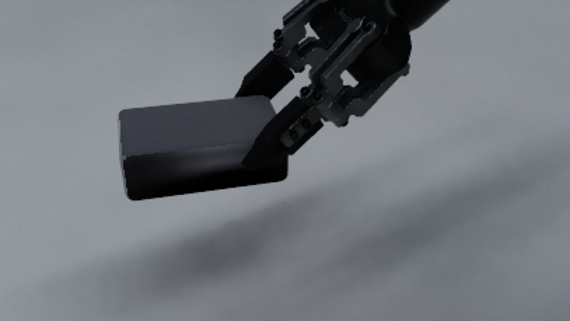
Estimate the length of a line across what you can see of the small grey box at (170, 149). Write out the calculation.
Actual size ≈ 7.9 cm
Opposite edges: (119, 156), (255, 138)
Apparent size = √((255 − 119)² + (156 − 138)²) = 137 px
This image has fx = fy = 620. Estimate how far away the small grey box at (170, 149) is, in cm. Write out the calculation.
Distance = focal length × actual size / apparent size = 620 × 7.9 / 137 = 35.8 cm
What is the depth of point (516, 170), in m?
0.543
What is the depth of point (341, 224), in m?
0.473
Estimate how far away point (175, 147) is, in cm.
35.8
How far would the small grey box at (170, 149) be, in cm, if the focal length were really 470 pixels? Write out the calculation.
Distance = focal length × actual size / apparent size = 470 × 7.9 / 137 = 27.1 cm
